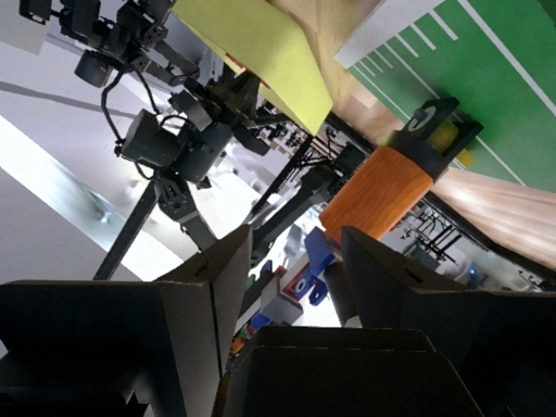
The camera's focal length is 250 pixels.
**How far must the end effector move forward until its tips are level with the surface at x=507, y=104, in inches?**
roughly 1.6 inches

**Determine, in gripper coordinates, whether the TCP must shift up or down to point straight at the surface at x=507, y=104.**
up

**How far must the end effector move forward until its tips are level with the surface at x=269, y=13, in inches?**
roughly 9.0 inches

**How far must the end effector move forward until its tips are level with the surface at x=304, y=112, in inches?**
roughly 12.5 inches

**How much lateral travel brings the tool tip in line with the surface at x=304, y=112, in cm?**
right by 2.4 centimeters

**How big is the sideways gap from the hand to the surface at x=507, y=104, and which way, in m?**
right by 0.108 meters

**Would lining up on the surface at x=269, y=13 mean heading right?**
no

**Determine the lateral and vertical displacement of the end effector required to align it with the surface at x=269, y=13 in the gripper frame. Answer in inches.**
left by 1.0 inches and up by 5.6 inches

